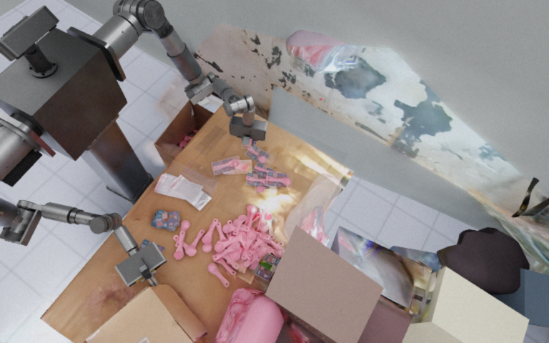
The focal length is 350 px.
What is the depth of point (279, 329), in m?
1.100
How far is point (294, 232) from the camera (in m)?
1.150
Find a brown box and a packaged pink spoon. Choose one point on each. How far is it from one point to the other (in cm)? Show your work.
Brown box: pixel (344, 291), depth ~ 108.1 cm
Packaged pink spoon: pixel (229, 165), depth ~ 154.0 cm
Offset in the image plane ~ 58.0 cm
Depth offset = 154.0 - 108.1 = 45.9 cm
Straight-line distance = sqrt(offset in the image plane**2 + depth offset**2) = sqrt(58.0**2 + 45.9**2) = 74.0 cm
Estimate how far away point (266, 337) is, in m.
1.050
